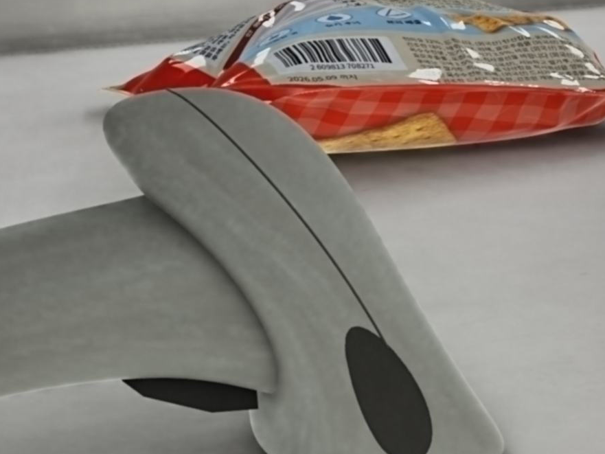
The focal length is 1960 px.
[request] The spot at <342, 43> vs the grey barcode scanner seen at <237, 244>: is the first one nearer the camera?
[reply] no
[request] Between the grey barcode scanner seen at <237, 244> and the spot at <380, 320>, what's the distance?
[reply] 32 mm
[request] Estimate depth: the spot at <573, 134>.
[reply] 723 mm
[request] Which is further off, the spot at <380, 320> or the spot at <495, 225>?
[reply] the spot at <495, 225>
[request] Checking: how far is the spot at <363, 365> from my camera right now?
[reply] 380 mm
